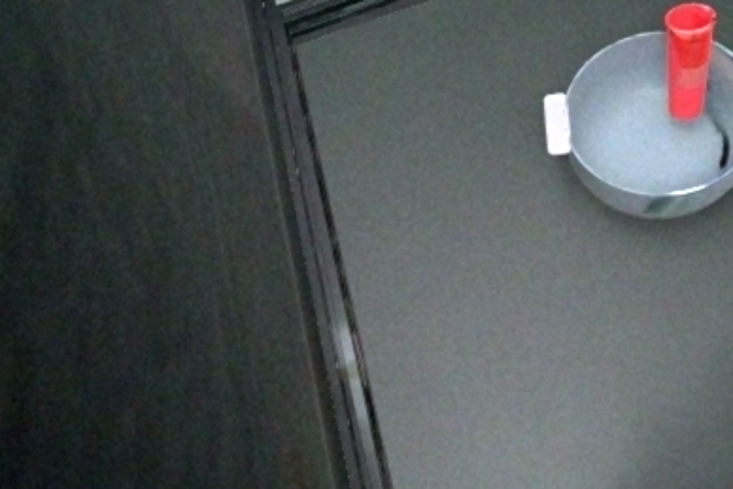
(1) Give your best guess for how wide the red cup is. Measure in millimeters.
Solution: The real-world width of the red cup is close to 24 mm.
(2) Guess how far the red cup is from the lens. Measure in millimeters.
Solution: In camera coordinates, the red cup has a depth of 475 mm.
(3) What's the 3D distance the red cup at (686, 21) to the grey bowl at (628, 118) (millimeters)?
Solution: The real-world distance between the red cup at (686, 21) and the grey bowl at (628, 118) is approximately 77 mm.
